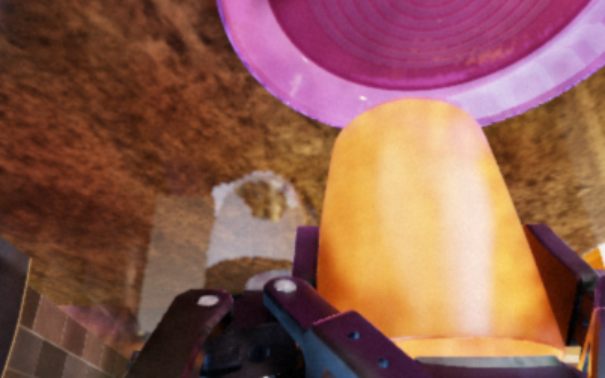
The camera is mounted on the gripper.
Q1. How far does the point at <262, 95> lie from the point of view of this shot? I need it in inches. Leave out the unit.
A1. 11.3

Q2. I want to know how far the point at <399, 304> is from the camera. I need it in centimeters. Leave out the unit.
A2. 11.8

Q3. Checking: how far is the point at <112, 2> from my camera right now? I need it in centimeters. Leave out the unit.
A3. 23.1

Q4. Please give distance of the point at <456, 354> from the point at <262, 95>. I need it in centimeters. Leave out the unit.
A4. 18.0

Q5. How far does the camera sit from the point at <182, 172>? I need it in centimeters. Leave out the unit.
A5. 36.4

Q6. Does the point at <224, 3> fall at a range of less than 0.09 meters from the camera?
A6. No.

